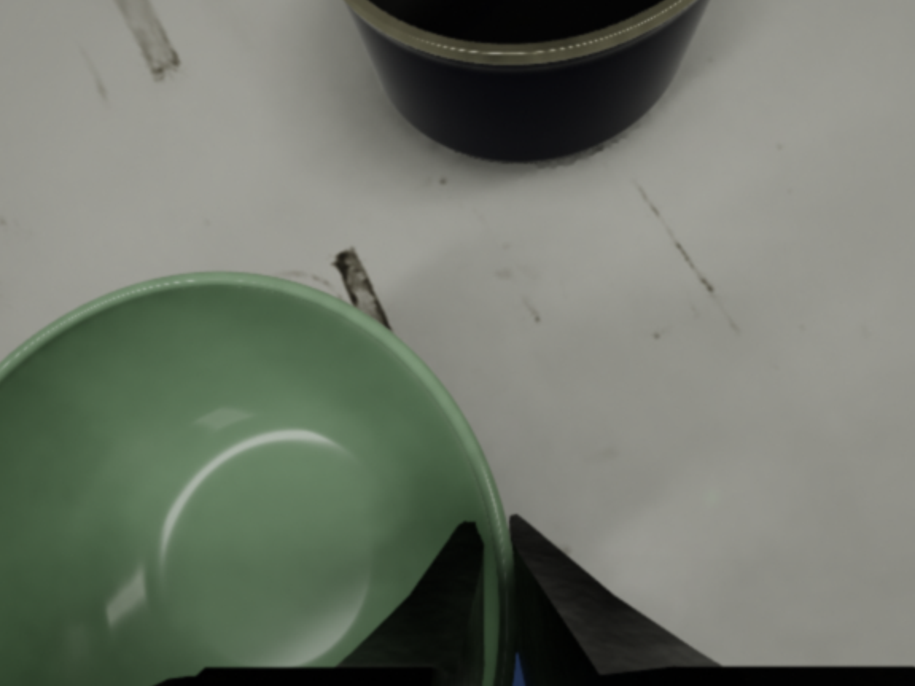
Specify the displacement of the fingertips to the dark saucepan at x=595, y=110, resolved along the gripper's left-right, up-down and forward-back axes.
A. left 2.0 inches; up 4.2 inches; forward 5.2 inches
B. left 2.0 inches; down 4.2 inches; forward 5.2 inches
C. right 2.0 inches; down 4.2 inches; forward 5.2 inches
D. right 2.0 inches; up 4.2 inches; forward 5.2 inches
D

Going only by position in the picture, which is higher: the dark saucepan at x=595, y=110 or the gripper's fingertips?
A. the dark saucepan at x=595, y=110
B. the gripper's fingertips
A

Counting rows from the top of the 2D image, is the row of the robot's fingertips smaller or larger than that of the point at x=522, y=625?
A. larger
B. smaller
B

